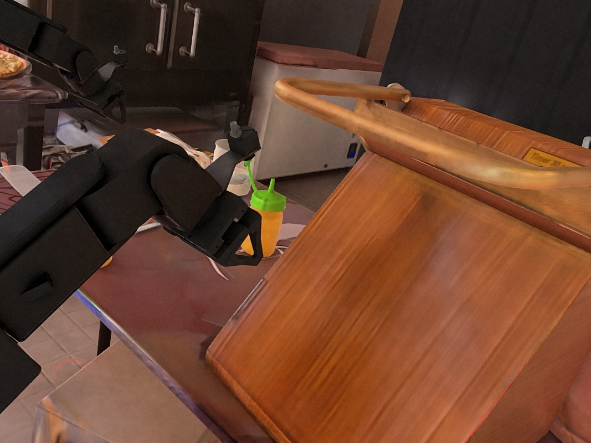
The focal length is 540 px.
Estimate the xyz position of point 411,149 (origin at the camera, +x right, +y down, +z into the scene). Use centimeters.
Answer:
(8.4, -5.2, 39.7)

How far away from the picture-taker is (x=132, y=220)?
0.484m

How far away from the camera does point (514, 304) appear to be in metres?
0.529

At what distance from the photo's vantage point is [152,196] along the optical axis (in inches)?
19.36

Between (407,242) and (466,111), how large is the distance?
0.701 ft

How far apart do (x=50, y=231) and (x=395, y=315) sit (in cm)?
35.0

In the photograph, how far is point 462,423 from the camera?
1.632 feet

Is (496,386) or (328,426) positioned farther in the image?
(328,426)

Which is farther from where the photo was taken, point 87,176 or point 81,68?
point 81,68

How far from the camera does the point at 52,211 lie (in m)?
0.427

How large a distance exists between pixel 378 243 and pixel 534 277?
0.168 m

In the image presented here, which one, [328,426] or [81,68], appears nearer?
[328,426]

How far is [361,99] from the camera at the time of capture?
2.138 ft

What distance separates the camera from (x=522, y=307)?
525 millimetres

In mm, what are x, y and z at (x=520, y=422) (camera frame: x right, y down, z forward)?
(238, 213, 583)

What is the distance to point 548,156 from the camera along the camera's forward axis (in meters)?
0.584

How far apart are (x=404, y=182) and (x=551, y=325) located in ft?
0.754

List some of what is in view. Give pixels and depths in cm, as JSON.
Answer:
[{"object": "translucent plastic strip", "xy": [25, 182], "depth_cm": 101.5}, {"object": "wooden box", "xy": [436, 210], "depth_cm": 61.5}]
